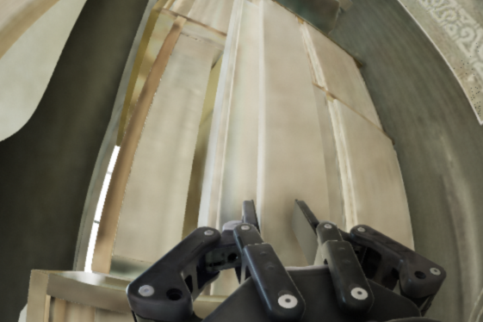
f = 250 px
How far should the hand move laterally to line up with the point at [254, 160]?
Answer:
1.1 cm to the left
What's the camera's distance to the point at [166, 39]?
Answer:
30.9 cm
How much do the fingers need to go left or right to get in line with the point at [166, 39]?
Answer:
12.3 cm to the left
The gripper needs to line up with the point at [0, 285]; what side-to-side move does that take?
Answer:
39.7 cm to the left
Tool tip moves 3.7 cm along its heading. Still short of the point at [0, 285] afterwards?
Answer:
Nope
How far should I advance the hand so its fingertips are level with the point at [254, 160]?
Answer:
3.7 cm
